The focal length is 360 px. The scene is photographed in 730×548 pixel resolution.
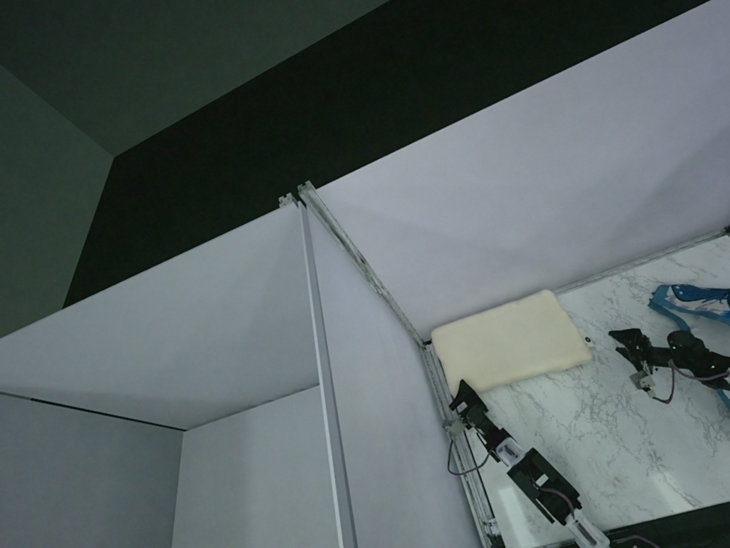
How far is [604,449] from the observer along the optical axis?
110.4cm

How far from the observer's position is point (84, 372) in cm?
116.1

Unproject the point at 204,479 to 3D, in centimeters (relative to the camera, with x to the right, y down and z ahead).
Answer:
(-68.6, 88.2, 154.4)

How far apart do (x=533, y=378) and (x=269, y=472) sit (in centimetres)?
108.6

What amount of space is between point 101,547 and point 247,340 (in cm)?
92.1

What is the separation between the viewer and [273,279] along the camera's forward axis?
3.170 ft

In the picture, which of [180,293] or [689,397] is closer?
[180,293]

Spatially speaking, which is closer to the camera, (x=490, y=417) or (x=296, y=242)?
(x=296, y=242)

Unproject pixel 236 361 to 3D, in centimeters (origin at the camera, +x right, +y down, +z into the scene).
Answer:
(-46.4, 31.5, 129.9)

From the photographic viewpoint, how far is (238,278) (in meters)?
0.936

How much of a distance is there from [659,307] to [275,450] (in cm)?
153.4

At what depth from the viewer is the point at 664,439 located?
106.4cm

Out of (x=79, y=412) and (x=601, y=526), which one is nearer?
(x=601, y=526)

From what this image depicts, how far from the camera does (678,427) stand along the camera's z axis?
41.97 inches

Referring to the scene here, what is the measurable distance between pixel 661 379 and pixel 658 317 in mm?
214

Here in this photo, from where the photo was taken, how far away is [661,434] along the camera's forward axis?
3.521 feet

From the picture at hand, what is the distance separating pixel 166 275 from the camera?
874 mm
